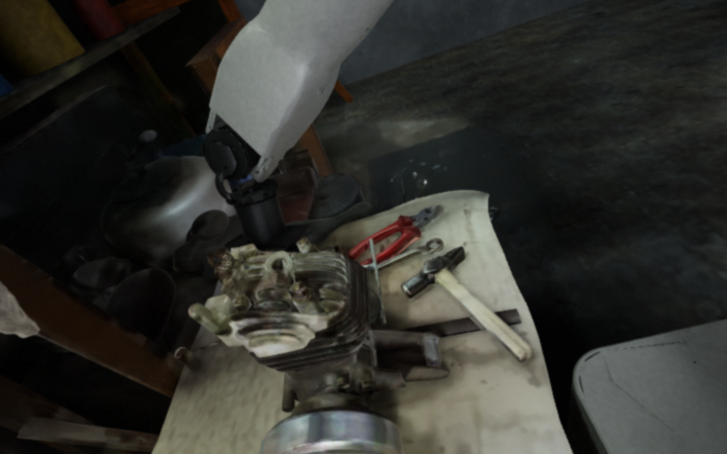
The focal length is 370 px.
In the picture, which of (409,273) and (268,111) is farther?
(409,273)

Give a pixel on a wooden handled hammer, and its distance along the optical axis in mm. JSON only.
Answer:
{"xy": [519, 350], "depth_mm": 398}

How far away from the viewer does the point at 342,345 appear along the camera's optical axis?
1.024ft

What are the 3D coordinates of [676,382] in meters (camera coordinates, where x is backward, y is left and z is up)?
(-0.401, -0.343, -0.170)

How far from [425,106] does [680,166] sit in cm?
97.8

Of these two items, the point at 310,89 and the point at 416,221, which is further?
the point at 416,221

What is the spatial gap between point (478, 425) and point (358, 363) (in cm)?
14.1

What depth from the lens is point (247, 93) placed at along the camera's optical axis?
381 millimetres

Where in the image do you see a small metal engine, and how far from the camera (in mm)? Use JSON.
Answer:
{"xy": [331, 408], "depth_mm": 310}

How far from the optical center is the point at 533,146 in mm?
1208

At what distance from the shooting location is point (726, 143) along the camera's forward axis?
0.966 meters

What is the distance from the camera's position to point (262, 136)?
0.402m

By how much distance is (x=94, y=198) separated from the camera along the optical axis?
116.0 cm

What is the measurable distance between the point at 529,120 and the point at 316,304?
130.2 centimetres

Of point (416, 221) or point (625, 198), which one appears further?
point (625, 198)

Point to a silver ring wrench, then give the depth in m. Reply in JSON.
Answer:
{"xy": [384, 265], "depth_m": 0.554}

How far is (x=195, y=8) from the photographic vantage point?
5.060ft

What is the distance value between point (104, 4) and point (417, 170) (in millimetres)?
1093

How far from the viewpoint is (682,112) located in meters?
1.109

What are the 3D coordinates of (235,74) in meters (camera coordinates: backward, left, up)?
(-0.376, 0.130, 0.155)
